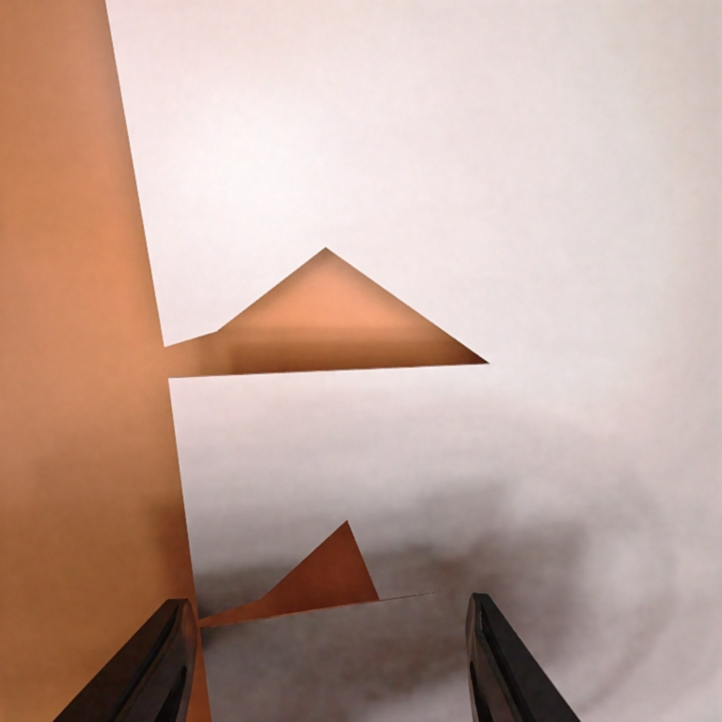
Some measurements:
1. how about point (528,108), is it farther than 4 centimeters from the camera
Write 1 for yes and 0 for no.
1
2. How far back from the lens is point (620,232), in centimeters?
about 7.9 centimeters
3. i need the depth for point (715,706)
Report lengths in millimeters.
about 169 millimeters
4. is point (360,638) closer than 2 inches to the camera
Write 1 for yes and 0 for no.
0
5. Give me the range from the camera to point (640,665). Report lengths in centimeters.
about 14.3 centimeters
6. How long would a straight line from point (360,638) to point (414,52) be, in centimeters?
about 12.0 centimeters
